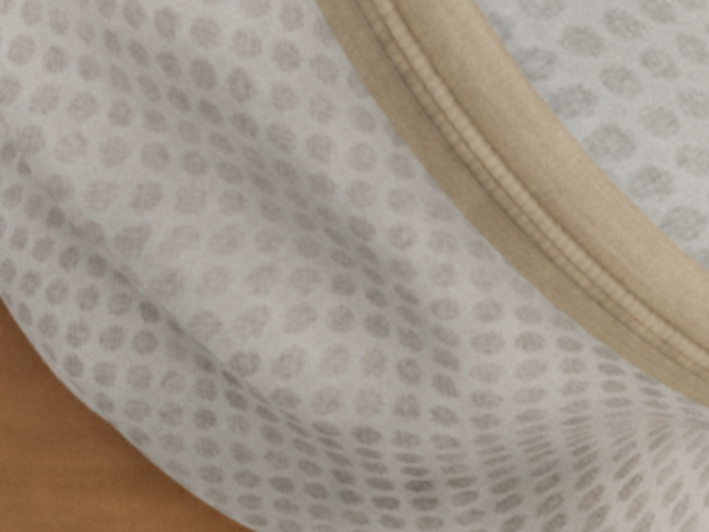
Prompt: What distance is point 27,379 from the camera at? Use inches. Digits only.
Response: 7.6

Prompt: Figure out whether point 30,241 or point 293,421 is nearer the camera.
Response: point 293,421

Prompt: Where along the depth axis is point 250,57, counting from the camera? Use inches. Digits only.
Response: 4.1

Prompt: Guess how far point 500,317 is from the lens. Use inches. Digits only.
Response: 4.2

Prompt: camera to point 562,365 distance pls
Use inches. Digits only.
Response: 4.3

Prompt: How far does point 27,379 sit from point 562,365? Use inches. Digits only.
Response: 4.6

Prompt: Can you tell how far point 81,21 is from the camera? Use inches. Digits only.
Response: 4.6

